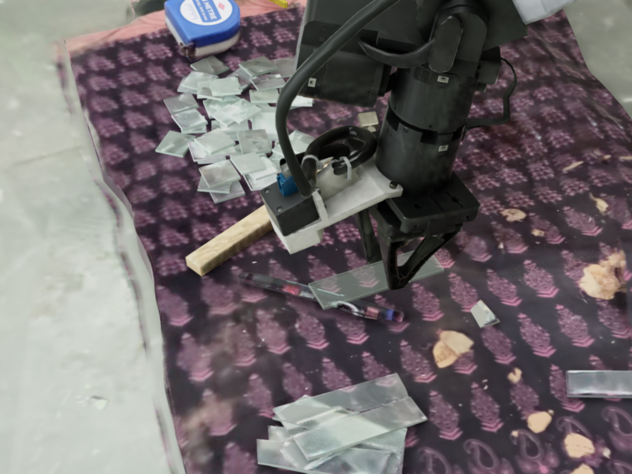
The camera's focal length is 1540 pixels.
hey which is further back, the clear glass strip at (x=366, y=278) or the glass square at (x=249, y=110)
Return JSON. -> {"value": "glass square"}
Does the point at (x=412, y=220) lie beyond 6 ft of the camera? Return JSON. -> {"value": false}
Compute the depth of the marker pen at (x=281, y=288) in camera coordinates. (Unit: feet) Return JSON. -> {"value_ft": 4.1}
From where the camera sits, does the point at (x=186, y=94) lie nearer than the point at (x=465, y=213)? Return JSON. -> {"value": false}
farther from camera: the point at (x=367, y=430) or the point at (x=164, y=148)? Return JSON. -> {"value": "point at (x=164, y=148)"}
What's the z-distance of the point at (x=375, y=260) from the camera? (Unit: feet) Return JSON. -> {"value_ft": 3.9}
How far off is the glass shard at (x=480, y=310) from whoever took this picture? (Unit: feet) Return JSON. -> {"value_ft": 4.1}
